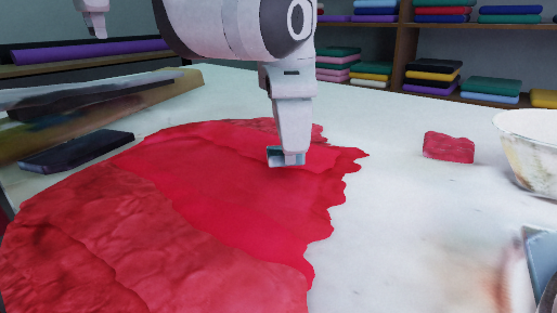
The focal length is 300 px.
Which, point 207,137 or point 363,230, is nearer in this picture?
point 363,230

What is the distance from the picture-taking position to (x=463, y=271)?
1.059 ft

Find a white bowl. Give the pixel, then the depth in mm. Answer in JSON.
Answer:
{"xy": [551, 152], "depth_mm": 383}

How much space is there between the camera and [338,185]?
49.4 centimetres

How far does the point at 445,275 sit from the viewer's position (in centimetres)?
32.0

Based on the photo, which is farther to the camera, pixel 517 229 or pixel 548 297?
pixel 517 229

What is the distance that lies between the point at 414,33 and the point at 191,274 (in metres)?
2.195

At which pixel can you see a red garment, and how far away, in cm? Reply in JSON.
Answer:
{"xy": [106, 257], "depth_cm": 36.8}

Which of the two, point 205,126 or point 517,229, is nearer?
point 517,229

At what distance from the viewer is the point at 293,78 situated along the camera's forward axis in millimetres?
390

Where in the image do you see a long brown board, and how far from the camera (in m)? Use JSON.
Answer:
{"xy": [9, 146], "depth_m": 0.644}

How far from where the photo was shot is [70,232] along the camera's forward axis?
1.360 feet

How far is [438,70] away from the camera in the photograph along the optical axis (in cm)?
173.9

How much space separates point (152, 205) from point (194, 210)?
0.064 metres

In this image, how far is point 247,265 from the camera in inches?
13.29

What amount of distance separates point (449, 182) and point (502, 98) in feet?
5.001

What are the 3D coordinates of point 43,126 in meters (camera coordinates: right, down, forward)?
(-0.525, -0.069, 0.717)

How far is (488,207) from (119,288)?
0.492m

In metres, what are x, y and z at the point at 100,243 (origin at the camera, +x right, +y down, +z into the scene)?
(-0.217, 0.106, 0.389)

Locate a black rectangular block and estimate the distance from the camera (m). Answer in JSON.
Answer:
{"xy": [81, 151], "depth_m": 0.630}

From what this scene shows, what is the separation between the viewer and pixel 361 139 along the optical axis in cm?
67.2
